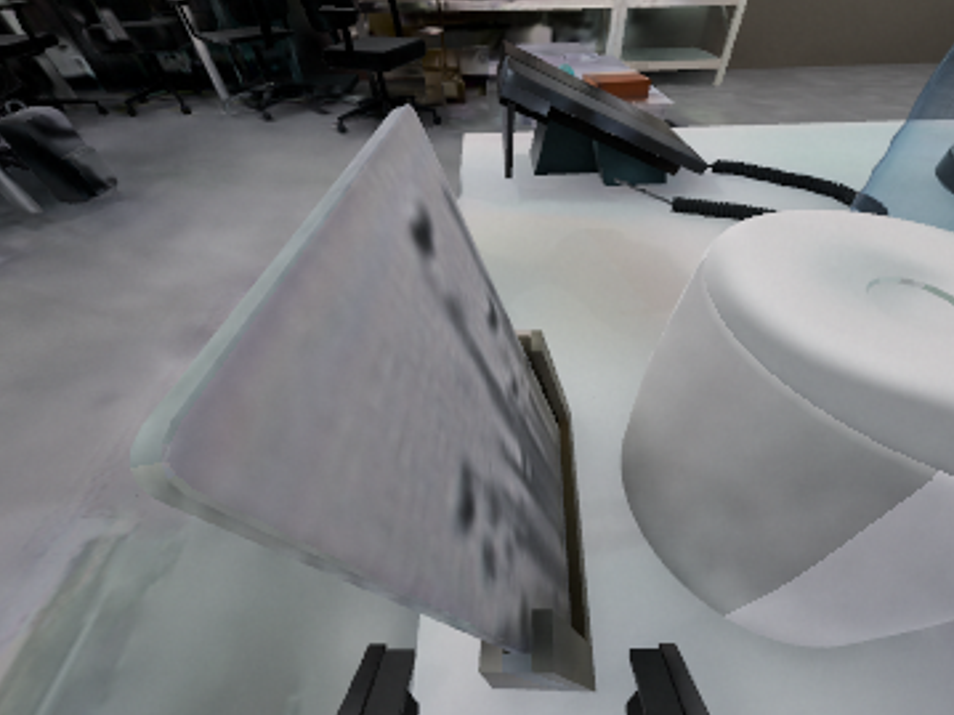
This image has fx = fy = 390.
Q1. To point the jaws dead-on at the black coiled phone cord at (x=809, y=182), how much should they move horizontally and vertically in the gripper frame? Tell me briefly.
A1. Just 26.1 centimetres to the right and 16.9 centimetres up.

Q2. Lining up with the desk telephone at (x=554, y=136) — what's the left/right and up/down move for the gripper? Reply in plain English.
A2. 3.2 centimetres to the right and 21.3 centimetres up, then it's aligned.

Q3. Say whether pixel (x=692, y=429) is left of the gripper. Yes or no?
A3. No

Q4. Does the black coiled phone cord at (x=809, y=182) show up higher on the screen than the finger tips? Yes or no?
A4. Yes.

